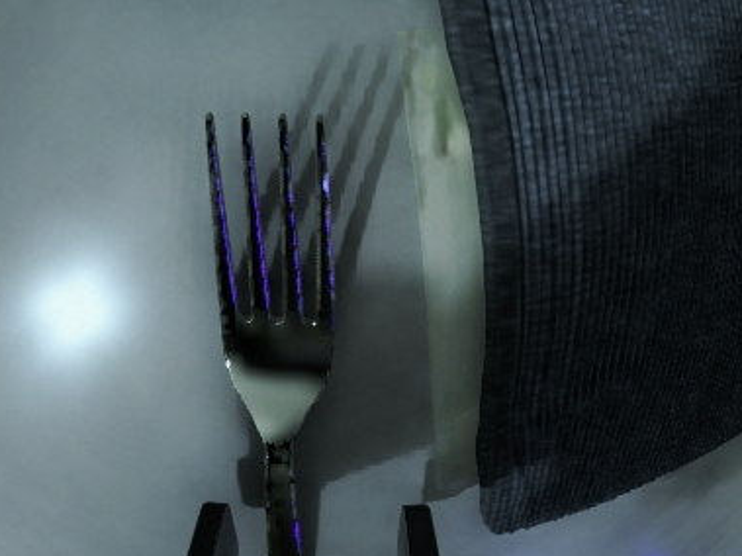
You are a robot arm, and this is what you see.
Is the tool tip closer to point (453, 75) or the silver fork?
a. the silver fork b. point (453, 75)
a. the silver fork

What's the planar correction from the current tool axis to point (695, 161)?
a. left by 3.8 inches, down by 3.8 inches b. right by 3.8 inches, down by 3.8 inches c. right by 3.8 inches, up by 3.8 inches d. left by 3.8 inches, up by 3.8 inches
c. right by 3.8 inches, up by 3.8 inches

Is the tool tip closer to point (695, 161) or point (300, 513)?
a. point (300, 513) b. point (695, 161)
a. point (300, 513)

